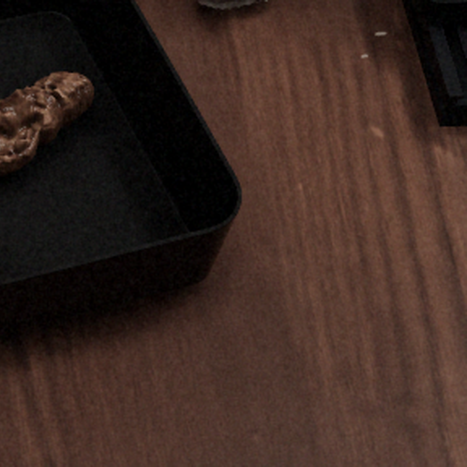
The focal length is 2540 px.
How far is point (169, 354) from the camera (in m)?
1.041
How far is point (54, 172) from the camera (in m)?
1.094
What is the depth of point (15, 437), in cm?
100.6
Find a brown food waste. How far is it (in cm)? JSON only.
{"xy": [8, 140], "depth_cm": 108.6}
